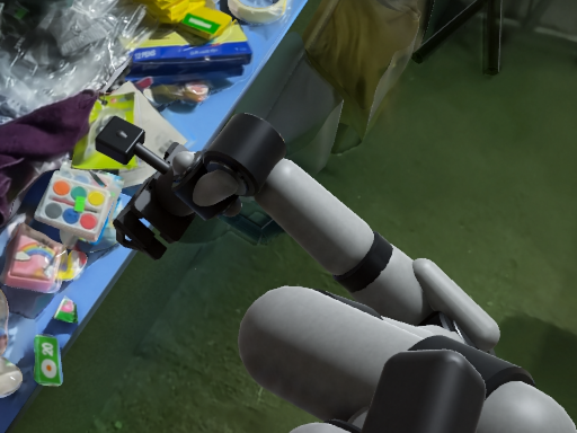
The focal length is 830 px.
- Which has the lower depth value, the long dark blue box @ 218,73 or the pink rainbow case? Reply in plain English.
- Comparing how far the long dark blue box @ 218,73 and the pink rainbow case are from the camera, the nearer is the pink rainbow case.
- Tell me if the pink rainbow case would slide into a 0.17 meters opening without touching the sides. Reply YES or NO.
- YES
